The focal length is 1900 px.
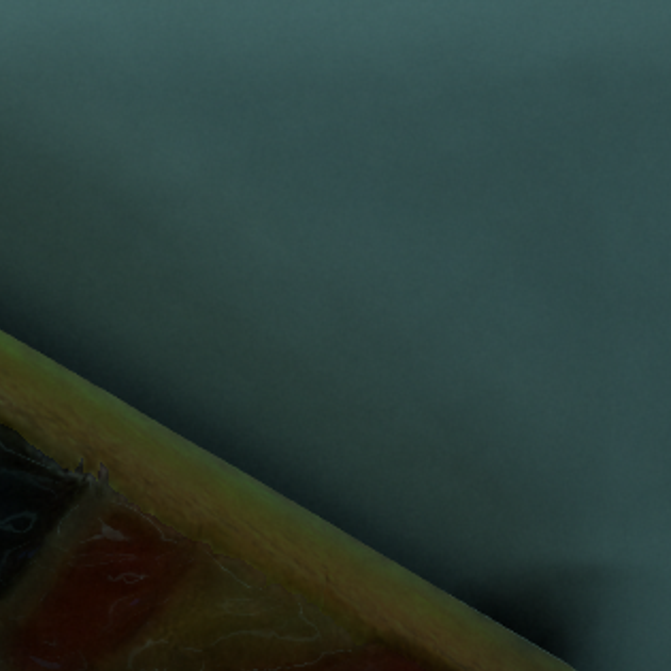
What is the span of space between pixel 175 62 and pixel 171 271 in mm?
15

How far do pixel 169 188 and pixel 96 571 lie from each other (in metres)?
0.026

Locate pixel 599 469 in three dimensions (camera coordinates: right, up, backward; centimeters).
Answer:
(1.9, -1.0, -13.9)

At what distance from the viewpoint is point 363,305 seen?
0.437ft

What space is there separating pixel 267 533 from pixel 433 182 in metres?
0.026

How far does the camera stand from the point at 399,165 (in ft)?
0.424

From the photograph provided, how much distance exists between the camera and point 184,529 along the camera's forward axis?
0.123 metres

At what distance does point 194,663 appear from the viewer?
126 millimetres

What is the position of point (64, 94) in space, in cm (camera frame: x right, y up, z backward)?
(-1.8, 1.6, -12.7)

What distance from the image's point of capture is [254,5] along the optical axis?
12.5 cm

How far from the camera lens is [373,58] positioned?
126 millimetres

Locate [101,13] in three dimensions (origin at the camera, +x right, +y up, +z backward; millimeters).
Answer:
(-15, 21, -125)

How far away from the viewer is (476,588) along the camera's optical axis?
0.468 feet

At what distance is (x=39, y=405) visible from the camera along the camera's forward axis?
0.124m

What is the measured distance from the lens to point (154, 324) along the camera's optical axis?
0.438 feet

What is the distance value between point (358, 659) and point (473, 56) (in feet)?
0.134

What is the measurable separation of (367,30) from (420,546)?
0.129 ft
